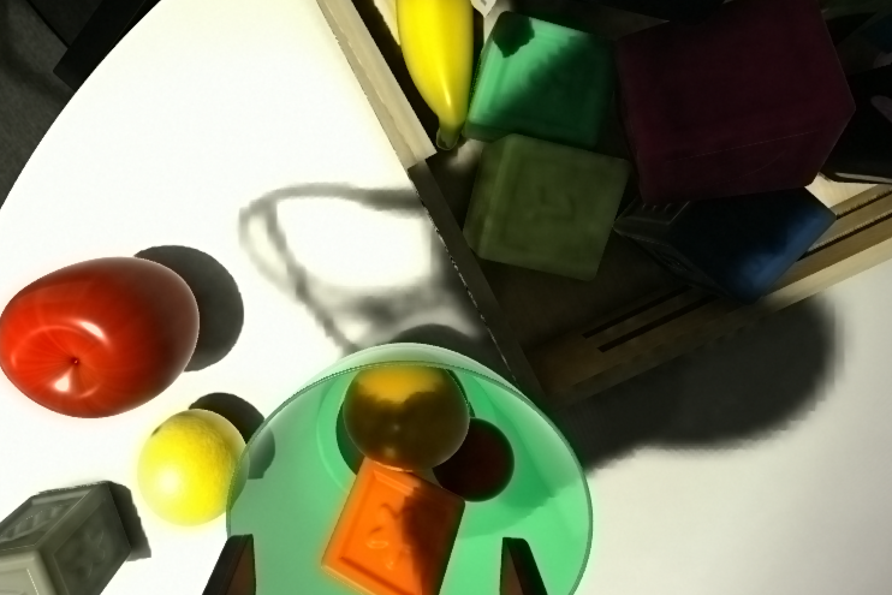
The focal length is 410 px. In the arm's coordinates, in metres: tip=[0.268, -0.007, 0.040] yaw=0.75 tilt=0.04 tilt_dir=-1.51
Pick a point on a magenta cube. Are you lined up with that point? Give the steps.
Magenta cube: at (773, 77)
Going straight down, the gripper lands at: (385, 440)
Error right in the picture ≈ 0.122 m
Error up in the picture ≈ 0.139 m
Picture right, in the arm's axes = (cos(yaw), sin(yaw)) = (cos(0.75), sin(0.75)) = (0.732, 0.682)
Picture up, in the arm's axes = (-sin(yaw), cos(yaw)) = (-0.682, 0.732)
Move = error right × picture right + error up × picture up = 0.122 × (0.732, 0.682) + 0.139 × (-0.682, 0.732) = (-0.005, 0.185) m
Target = tip + move = (0.268, -0.007) + (-0.005, 0.185) = (0.263, 0.178) m
Length of the move = √((-0.005)² + 0.185²) = 0.185 m
Lined up (within 0.02 m)? 0.185 ≥ 0.02, so no
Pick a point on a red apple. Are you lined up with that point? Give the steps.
Red apple: at (76, 349)
Going straight down, the gripper lands at: (385, 440)
Error right in the picture ≈ -0.132 m
Error up in the picture ≈ 0.037 m
Picture right, in the arm's axes = (cos(yaw), sin(yaw)) = (cos(0.75), sin(0.75)) = (0.732, 0.682)
Picture up, in the arm's axes = (-sin(yaw), cos(yaw)) = (-0.682, 0.732)
Move = error right × picture right + error up × picture up = -0.132 × (0.732, 0.682) + 0.037 × (-0.682, 0.732) = (-0.122, -0.063) m
Target = tip + move = (0.268, -0.007) + (-0.122, -0.063) = (0.146, -0.070) m
Length of the move = √((-0.122)² + (-0.063)²) = 0.137 m
Lined up (within 0.02 m)? 0.137 ≥ 0.02, so no
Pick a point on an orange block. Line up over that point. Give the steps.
Orange block: at (415, 540)
Going straight down, the gripper lands at: (385, 440)
Error right in the picture ≈ 0.012 m
Error up in the picture ≈ -0.048 m
Picture right, in the arm's axes = (cos(yaw), sin(yaw)) = (cos(0.75), sin(0.75)) = (0.732, 0.682)
Picture up, in the arm's axes = (-sin(yaw), cos(yaw)) = (-0.682, 0.732)
Move = error right × picture right + error up × picture up = 0.012 × (0.732, 0.682) + (-0.048) × (-0.682, 0.732) = (0.042, -0.027) m
Target = tip + move = (0.268, -0.007) + (0.042, -0.027) = (0.310, -0.034) m
Length of the move = √(0.042² + (-0.027)²) = 0.050 m
Lined up already (within 0.02 m)? 0.050 ≥ 0.02, so no
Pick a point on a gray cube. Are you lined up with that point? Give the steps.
Gray cube: at (57, 578)
Going straight down, the gripper lands at: (385, 440)
Error right in the picture ≈ -0.176 m
Error up in the picture ≈ -0.101 m
Picture right, in the arm's axes = (cos(yaw), sin(yaw)) = (cos(0.75), sin(0.75)) = (0.732, 0.682)
Picture up, in the arm's axes = (-sin(yaw), cos(yaw)) = (-0.682, 0.732)
Move = error right × picture right + error up × picture up = -0.176 × (0.732, 0.682) + (-0.101) × (-0.682, 0.732) = (-0.060, -0.194) m
Target = tip + move = (0.268, -0.007) + (-0.060, -0.194) = (0.208, -0.201) m
Length of the move = √((-0.060)² + (-0.194)²) = 0.203 m
Lined up (within 0.02 m)? 0.203 ≥ 0.02, so no
